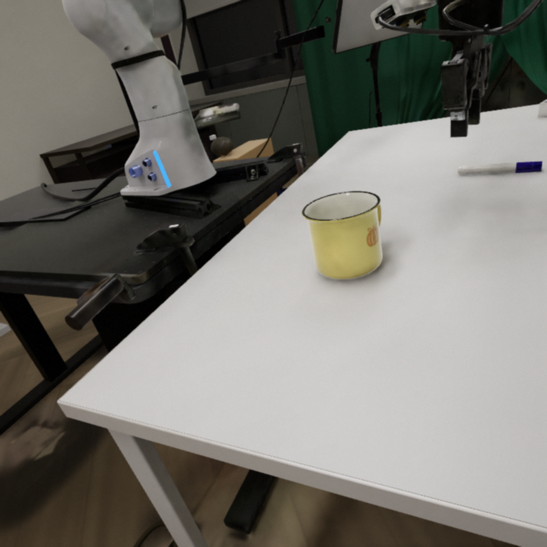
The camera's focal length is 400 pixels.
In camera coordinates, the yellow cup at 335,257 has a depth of 48.8 cm.
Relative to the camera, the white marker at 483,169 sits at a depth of 71.6 cm.
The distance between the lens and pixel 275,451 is 30.7 cm.
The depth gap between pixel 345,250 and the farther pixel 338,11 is 94.0 cm.
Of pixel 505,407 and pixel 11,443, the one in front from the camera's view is pixel 505,407.
